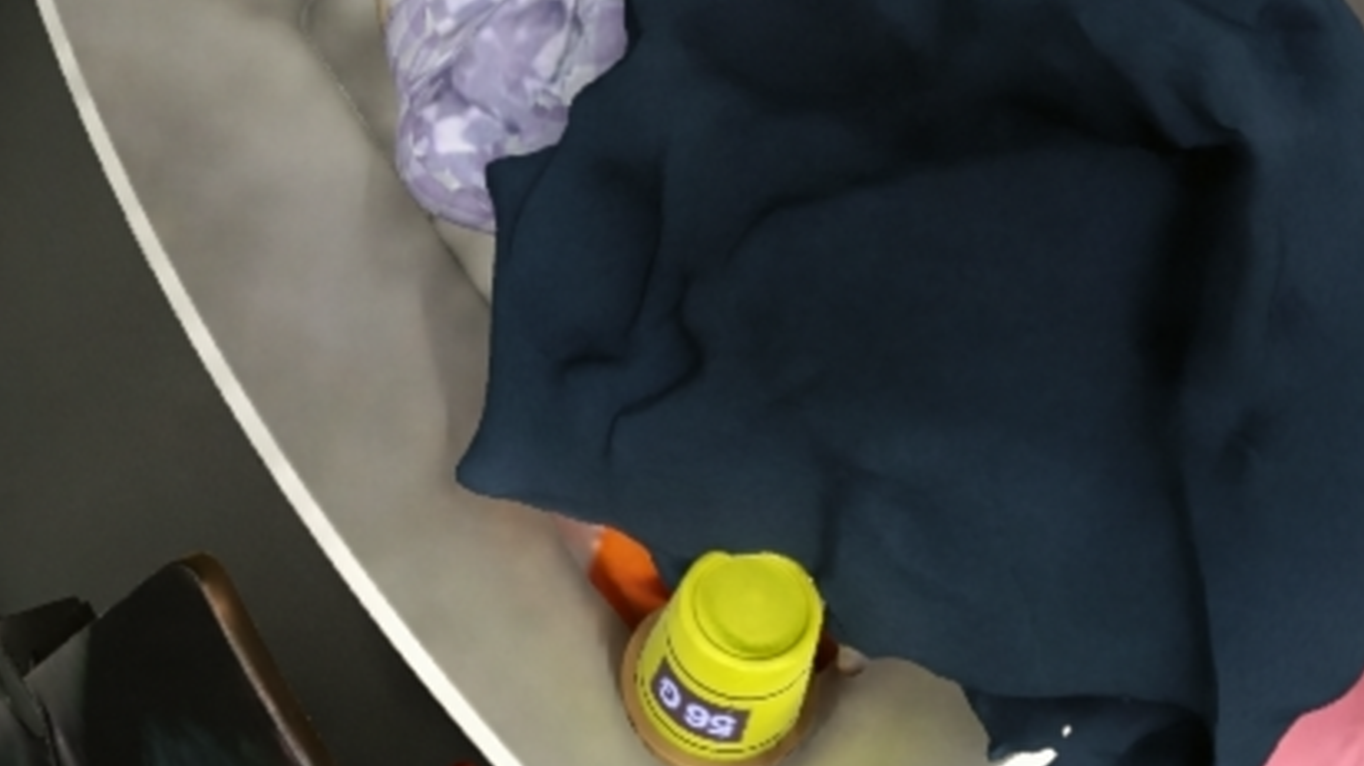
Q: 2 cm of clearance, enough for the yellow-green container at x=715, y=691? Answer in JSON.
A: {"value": false}
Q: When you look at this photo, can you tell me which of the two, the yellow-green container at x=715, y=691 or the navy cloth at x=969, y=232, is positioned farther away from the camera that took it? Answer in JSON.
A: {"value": "yellow-green container"}
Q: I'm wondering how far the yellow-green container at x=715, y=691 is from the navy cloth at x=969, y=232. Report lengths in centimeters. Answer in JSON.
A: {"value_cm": 11.3}
